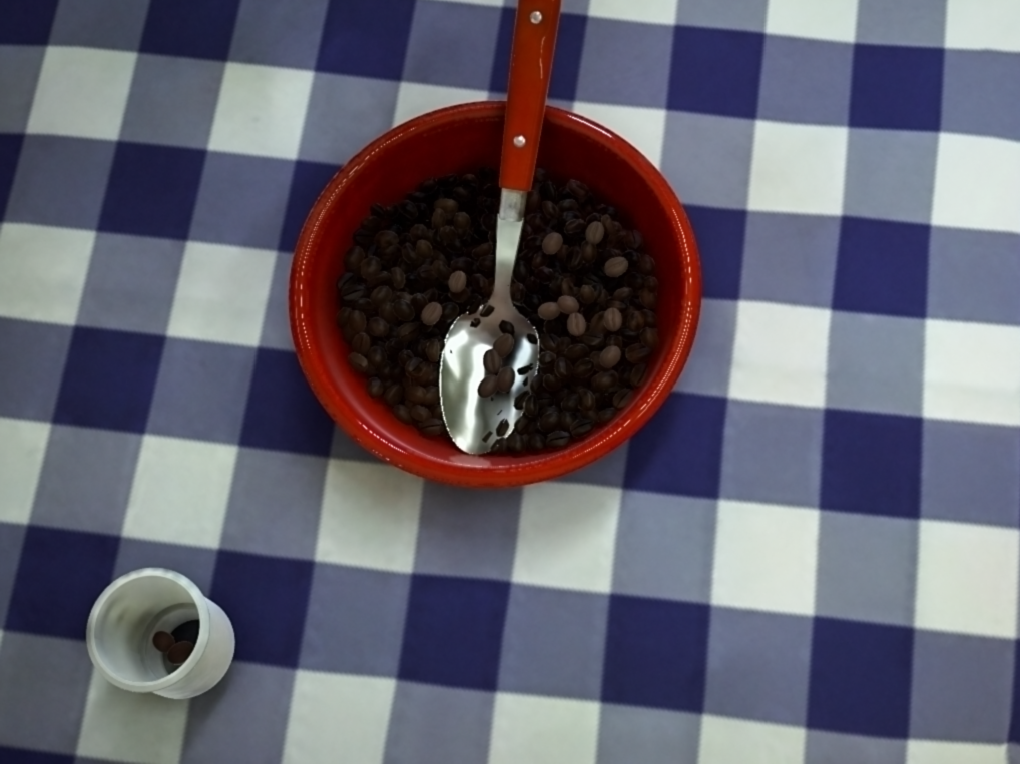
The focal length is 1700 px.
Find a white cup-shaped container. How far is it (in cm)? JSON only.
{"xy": [130, 606], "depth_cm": 64.3}
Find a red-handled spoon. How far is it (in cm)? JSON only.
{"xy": [533, 69], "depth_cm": 68.8}
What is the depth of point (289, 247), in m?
0.740
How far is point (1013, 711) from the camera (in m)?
0.673
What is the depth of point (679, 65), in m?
0.767
